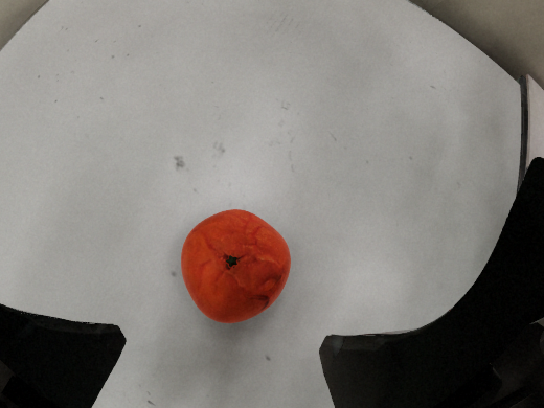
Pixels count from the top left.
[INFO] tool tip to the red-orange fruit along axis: 1.0 inches
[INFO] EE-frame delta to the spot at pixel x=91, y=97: 5.7 inches left, 4.6 inches up, 6.7 inches forward
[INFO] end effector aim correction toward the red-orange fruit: 0.0 inches right, 0.5 inches up
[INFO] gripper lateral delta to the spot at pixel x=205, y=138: 0.9 inches left
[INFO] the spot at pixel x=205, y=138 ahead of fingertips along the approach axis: 5.5 inches
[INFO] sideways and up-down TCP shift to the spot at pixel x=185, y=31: 2.2 inches left, 7.3 inches up
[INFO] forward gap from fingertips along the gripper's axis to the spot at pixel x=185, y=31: 8.3 inches
